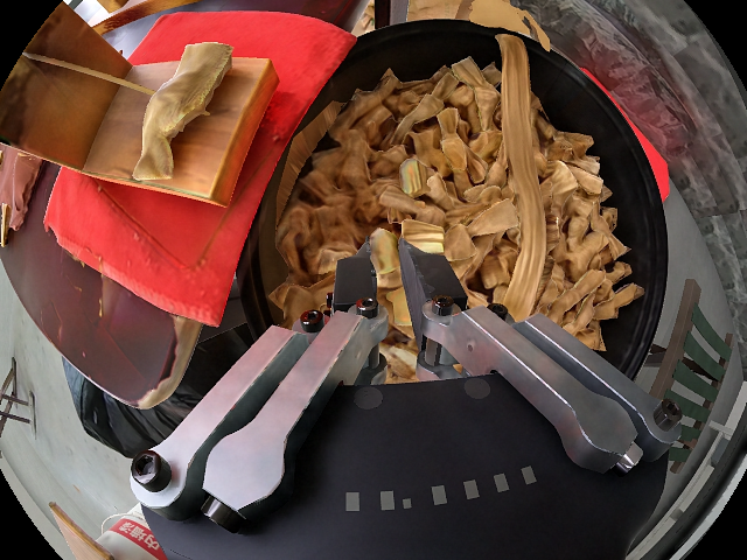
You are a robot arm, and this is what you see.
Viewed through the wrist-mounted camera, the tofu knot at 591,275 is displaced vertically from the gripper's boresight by 4.4 cm down.
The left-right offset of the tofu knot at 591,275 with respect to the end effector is 18.4 cm to the right.
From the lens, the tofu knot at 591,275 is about 19.8 cm away.
